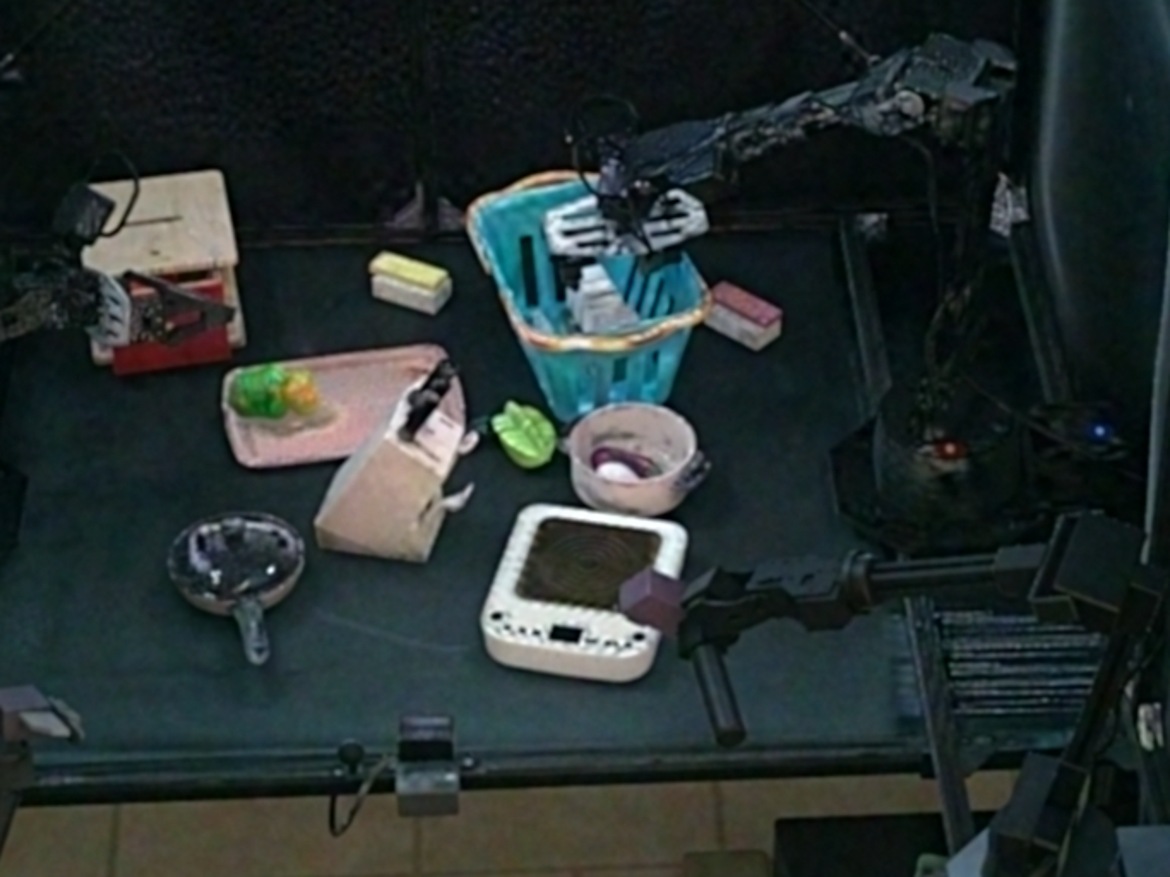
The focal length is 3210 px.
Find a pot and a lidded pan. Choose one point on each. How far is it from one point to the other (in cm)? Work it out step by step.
Pot: at (653, 434), depth ≈ 299.1 cm
Lidded pan: at (244, 538), depth ≈ 283.4 cm
Offset across the image ≈ 37.5 cm
Depth offset = 299.1 − 283.4 = 15.7 cm
Straight-line distance = √(offset across the image² + depth offset²) = √(37.5² + 15.7²) = 40.7 cm
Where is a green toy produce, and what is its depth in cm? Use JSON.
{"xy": [514, 430], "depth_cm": 298.2}
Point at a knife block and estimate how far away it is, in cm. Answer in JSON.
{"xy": [384, 468], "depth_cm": 282.5}
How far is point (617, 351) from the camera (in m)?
2.96
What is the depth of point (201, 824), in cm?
368.0
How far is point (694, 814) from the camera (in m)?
3.68
